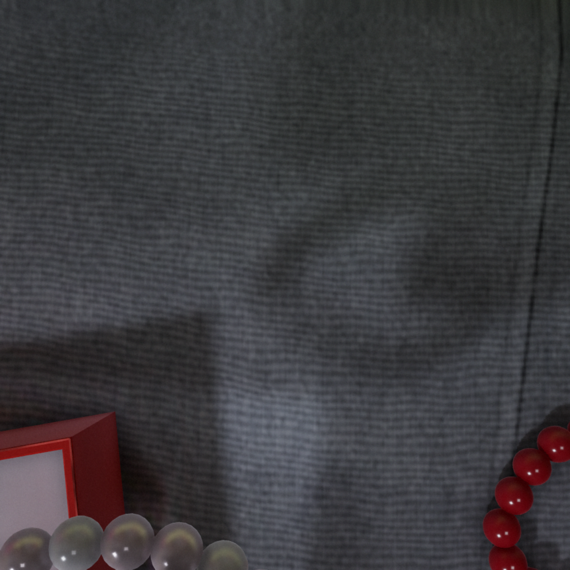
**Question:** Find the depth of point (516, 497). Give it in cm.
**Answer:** 13.9

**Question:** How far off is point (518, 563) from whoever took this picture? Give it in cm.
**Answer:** 13.8

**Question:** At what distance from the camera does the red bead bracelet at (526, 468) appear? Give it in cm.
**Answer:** 14.0

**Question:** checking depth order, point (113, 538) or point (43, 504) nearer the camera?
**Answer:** point (113, 538)

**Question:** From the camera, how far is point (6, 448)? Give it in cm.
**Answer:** 11.4

